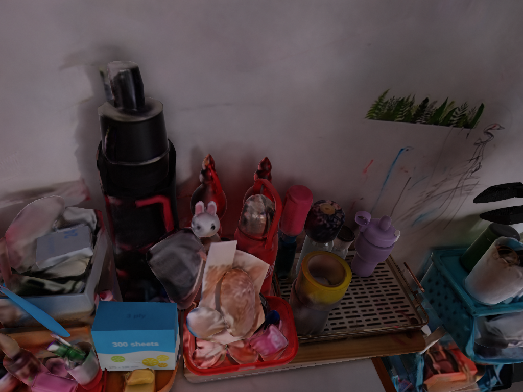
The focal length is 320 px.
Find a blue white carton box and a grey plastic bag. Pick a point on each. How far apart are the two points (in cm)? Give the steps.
Blue white carton box: pixel (131, 344), depth: about 55.8 cm
Grey plastic bag: pixel (184, 277), depth: about 55.3 cm
Gap across the image: about 15.1 cm
Depth gap = 55.8 - 55.3 = 0.5 cm
Total distance = sqrt(gap across the image^2 + depth gap^2) = sqrt(15.1^2 + 0.5^2) = 15.1 cm
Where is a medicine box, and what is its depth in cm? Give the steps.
Pixel: (68, 251)
Edges: (59, 232), (66, 261)
Size in pixels = sqrt((66 - 59)^2 + (261 - 232)^2) = 30 px
Real size: about 5.5 cm
Depth = focal length * real size / size in pixels = 320 * 5.5 / 30 = 58.7 cm
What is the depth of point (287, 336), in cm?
63.6
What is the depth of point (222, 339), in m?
0.549
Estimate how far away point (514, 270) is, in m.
0.786
